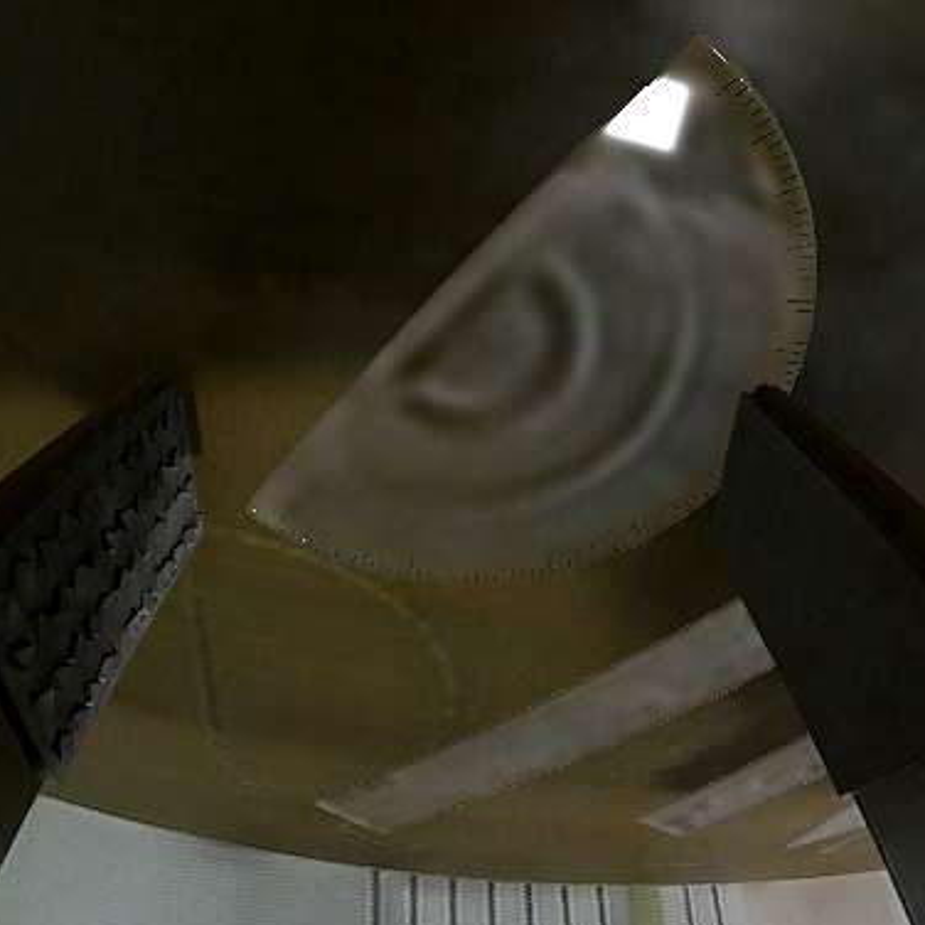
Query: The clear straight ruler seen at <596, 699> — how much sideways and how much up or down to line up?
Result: 1.3in to the right, 2.9in down.
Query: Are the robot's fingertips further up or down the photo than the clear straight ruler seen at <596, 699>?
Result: Up.
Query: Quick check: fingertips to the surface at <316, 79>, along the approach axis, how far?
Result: 0.3in.
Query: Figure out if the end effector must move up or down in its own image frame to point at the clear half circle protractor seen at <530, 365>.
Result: Up.
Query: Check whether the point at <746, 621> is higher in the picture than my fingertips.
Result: No.
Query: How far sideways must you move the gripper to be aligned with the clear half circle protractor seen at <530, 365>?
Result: 0.4in to the right.
